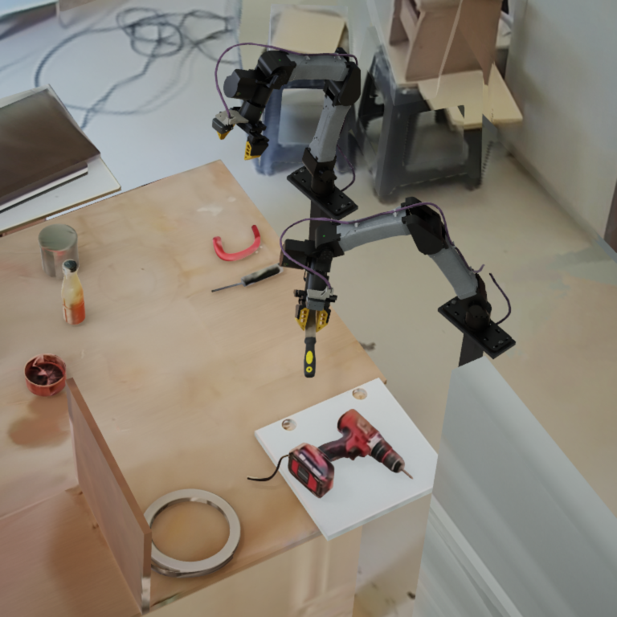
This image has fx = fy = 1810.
The distance separating the round red container seen at [44, 381] and the grey edge banding roll seen at [218, 563] is roughly 69cm.
The range from the camera to the hand file seen at [310, 328] is 451cm.
The direct distance between the spot at [17, 188] and the red cordless drill seen at [309, 467] works out to 129cm.
